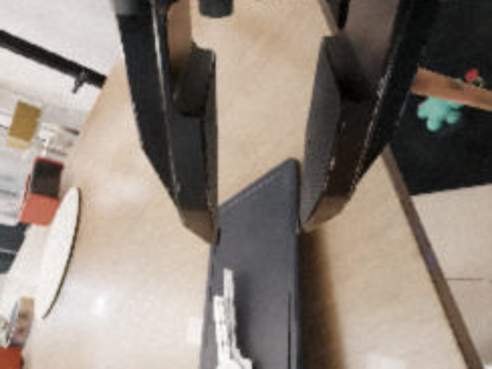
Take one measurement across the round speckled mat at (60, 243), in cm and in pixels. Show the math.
Physical span ≈ 19.2 cm
Opposite edges: (42, 318), (74, 187)
Span in the image = √((74 - 42)² + (318 - 187)²) = 135 px
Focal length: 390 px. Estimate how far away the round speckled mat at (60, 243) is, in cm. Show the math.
Distance = focal length × physical span / span in the image = 390 × 19.2 / 135 = 55.5 cm
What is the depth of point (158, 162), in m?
0.088
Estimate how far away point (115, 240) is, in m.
0.374
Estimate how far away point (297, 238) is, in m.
0.152
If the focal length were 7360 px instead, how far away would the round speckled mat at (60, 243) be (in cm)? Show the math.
Distance = focal length × physical span / span in the image = 7360 × 19.2 / 135 = 1046.8 cm
